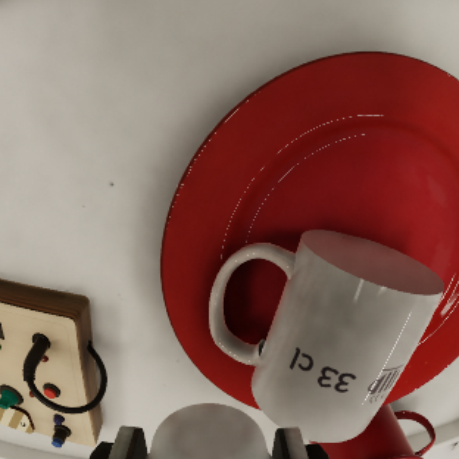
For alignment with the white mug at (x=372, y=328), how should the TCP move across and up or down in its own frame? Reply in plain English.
6.9 centimeters to the right and 1.6 centimeters up to line up with the white mug at (x=372, y=328).
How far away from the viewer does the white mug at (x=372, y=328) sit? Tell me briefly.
It's about 12.8 centimeters away.
